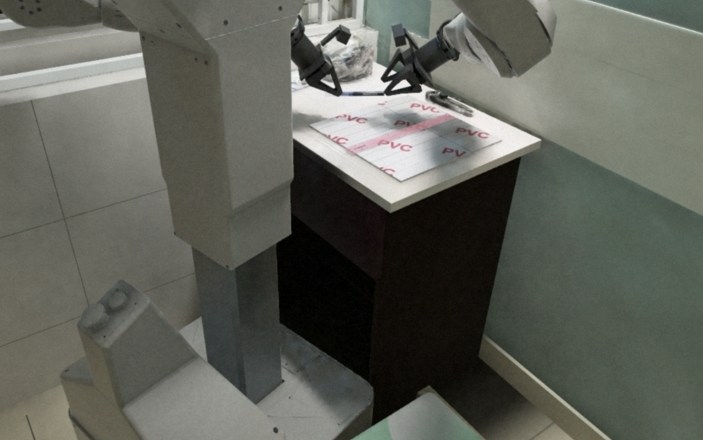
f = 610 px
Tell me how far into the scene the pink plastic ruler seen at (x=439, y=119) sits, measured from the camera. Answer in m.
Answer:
~1.40 meters
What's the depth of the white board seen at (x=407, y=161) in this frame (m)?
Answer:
~1.23 meters
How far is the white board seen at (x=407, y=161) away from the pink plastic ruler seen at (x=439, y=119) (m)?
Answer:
~0.22 meters
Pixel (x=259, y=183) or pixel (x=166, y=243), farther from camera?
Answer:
pixel (x=166, y=243)
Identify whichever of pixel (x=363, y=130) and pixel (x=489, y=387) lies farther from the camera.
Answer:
pixel (x=489, y=387)
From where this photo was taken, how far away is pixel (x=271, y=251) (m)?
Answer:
~1.17 meters
